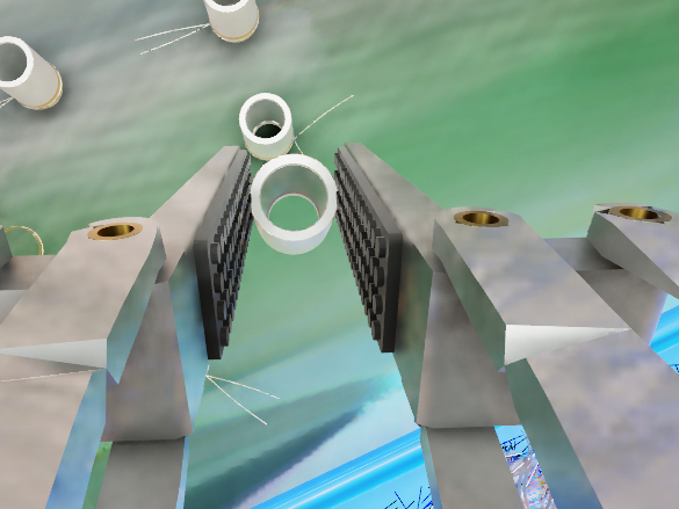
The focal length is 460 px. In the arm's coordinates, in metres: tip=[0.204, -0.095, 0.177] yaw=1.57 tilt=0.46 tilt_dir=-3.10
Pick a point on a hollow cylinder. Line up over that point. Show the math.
Hollow cylinder: pixel (36, 80)
Going straight down, the gripper lands at: (297, 232)
Offset right in the image ≈ -0.125 m
Offset up in the image ≈ 0.075 m
Image right, in the arm's axes = (cos(yaw), sin(yaw)) = (cos(1.57), sin(1.57)) = (0.001, 1.000)
Image up, in the arm's axes = (-sin(yaw), cos(yaw)) = (-1.000, 0.001)
Move = offset right × image right + offset up × image up = -0.125 × (0.001, 1.000) + 0.075 × (-1.000, 0.001) = (-0.075, -0.125) m
New position = tip + move = (0.204, -0.095) + (-0.075, -0.125) = (0.129, -0.220) m
Length of the move = √((-0.075)² + (-0.125)²) = 0.146 m
Lined up before the move (within 0.02 m)? 0.146 ≥ 0.02, so no
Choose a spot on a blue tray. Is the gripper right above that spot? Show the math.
Blue tray: pixel (398, 458)
Going straight down, the gripper lands at: (297, 232)
Offset right in the image ≈ 0.040 m
Offset up in the image ≈ -0.105 m
Image right, in the arm's axes = (cos(yaw), sin(yaw)) = (cos(1.57), sin(1.57)) = (0.001, 1.000)
Image up, in the arm's axes = (-sin(yaw), cos(yaw)) = (-1.000, 0.001)
Move = offset right × image right + offset up × image up = 0.040 × (0.001, 1.000) + (-0.105) × (-1.000, 0.001) = (0.105, 0.040) m
New position = tip + move = (0.204, -0.095) + (0.105, 0.040) = (0.309, -0.055) m
Length of the move = √(0.105² + 0.040²) = 0.112 m
Lined up (within 0.02 m)? 0.112 ≥ 0.02, so no
